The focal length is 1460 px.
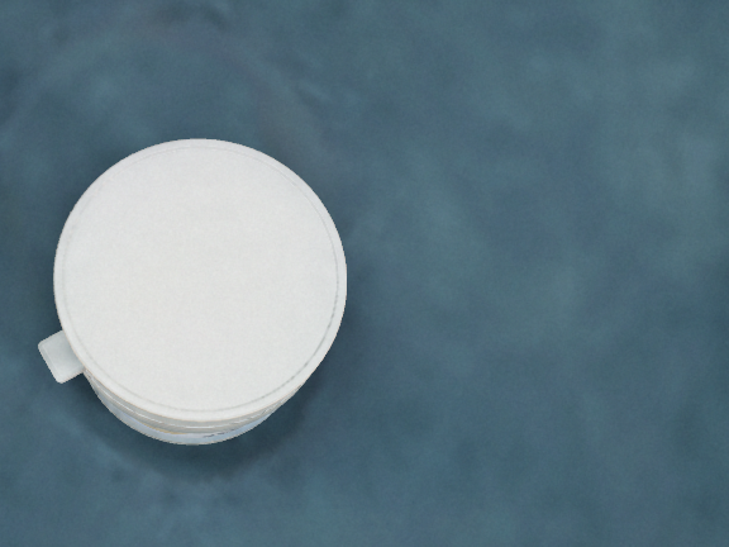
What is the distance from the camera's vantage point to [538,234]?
328 mm

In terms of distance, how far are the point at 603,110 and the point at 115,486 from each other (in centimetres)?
14.0

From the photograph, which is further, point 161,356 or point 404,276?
point 404,276

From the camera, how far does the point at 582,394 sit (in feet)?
1.049

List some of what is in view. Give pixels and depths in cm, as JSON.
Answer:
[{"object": "small jar", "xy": [162, 431], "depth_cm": 29.4}]

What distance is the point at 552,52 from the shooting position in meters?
0.341

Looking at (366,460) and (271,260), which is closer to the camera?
(271,260)

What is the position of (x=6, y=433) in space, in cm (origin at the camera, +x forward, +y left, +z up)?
(29.9, 7.4, -3.3)

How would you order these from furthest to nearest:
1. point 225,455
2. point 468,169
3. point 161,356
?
1. point 468,169
2. point 225,455
3. point 161,356

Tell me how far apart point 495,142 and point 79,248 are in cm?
11.0

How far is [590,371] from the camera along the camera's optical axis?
321mm

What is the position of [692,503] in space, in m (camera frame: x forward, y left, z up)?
(0.317, -0.071, -0.050)

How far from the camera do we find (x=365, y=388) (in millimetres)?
313

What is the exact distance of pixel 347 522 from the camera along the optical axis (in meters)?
0.305

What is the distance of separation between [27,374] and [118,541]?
0.130 ft

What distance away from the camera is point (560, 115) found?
0.337m

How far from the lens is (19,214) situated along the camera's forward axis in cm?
31.2

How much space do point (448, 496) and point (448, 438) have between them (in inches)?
0.49
